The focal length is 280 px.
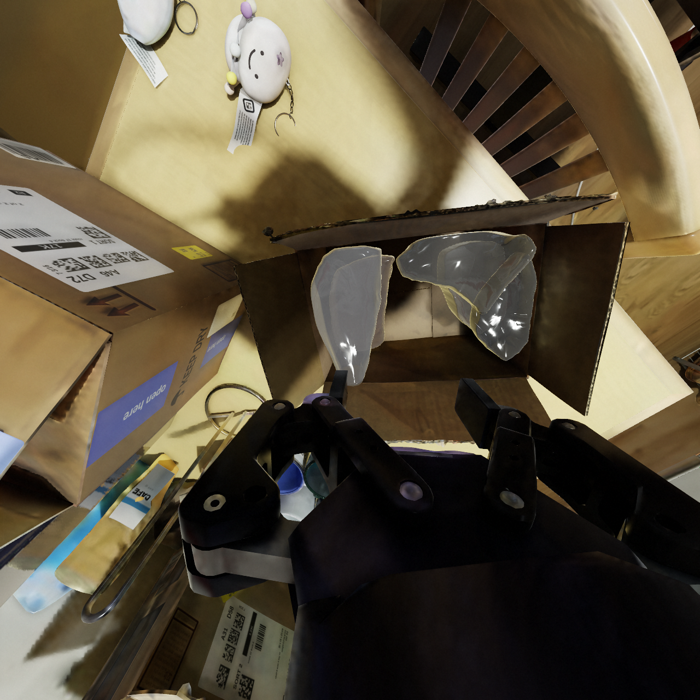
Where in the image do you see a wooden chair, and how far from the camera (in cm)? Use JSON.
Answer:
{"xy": [653, 133], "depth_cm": 24.6}

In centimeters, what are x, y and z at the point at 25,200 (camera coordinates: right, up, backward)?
(-29.8, 13.7, -25.3)

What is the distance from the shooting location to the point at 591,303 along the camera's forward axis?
206mm

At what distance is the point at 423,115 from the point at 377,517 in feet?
1.391

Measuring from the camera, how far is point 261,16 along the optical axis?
0.310 m

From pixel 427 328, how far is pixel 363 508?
384 millimetres

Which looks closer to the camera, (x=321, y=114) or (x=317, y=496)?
(x=321, y=114)

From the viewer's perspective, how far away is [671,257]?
1.035m

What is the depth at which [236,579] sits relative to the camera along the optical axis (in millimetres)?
72

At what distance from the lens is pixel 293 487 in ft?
1.632

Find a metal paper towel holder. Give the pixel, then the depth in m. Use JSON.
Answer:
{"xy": [92, 618], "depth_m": 0.255}

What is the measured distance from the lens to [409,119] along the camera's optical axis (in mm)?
334

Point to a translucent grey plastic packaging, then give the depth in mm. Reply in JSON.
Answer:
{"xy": [505, 278], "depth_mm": 254}

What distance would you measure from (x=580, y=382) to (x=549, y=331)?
0.053 metres

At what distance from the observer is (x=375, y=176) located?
1.185ft

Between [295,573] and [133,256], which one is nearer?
[295,573]

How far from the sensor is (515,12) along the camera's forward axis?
251mm

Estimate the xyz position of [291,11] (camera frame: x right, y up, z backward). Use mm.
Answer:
(-65, 375, -306)

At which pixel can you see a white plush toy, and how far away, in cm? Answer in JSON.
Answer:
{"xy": [258, 63], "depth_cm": 28.5}

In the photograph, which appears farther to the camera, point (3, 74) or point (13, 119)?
point (13, 119)

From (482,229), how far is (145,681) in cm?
69.3
